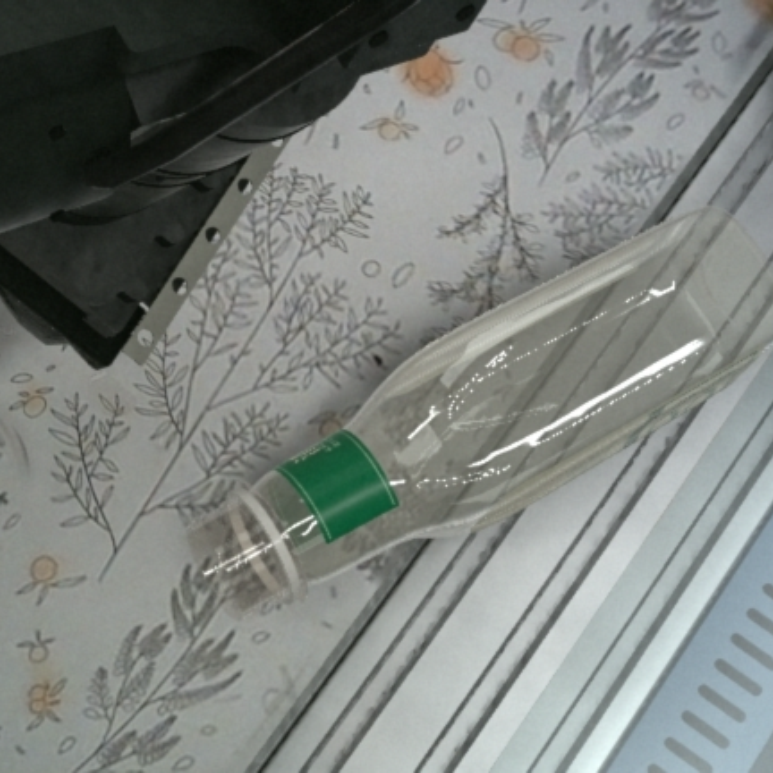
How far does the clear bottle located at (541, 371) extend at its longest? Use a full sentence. The longest visible dimension of the clear bottle located at (541, 371) is 21.2 cm.
